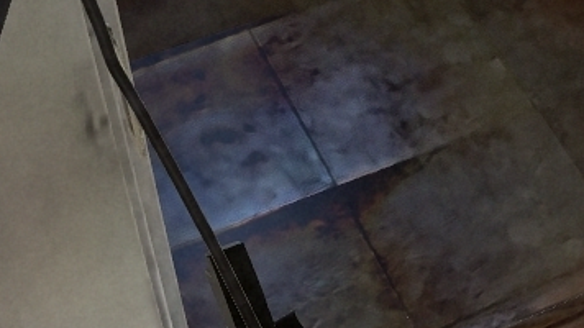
In the real scene, the spot at pixel x=279, y=176 and the spot at pixel x=345, y=207 are separated by 0.1 m, point to point.
The spot at pixel x=553, y=0 lies at a distance from the spot at pixel x=189, y=81 of about 0.5 m.
The distance separating the spot at pixel x=522, y=13 and the spot at pixel x=399, y=154 is roughly 0.3 m.
The camera is separated from the spot at pixel x=553, y=0 by 1.8 m.
The depth at the spot at pixel x=345, y=207 is 1.6 m.
